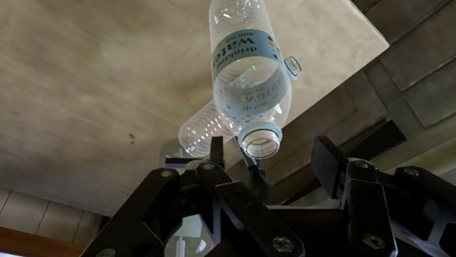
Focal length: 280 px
Question: How big is the sideways gap from the hand to the water bottle at pixel <257, 112>, and which way?
Answer: 3 mm to the left

Question: What's the depth of the water bottle at pixel <257, 112> in this frame?
A: 137 mm
B: 272 mm
C: 193 mm
Answer: C

Question: How far vertically does the water bottle at pixel <257, 112> sit from the gripper's forward line, in the gripper's own frame?
Answer: 16 mm up

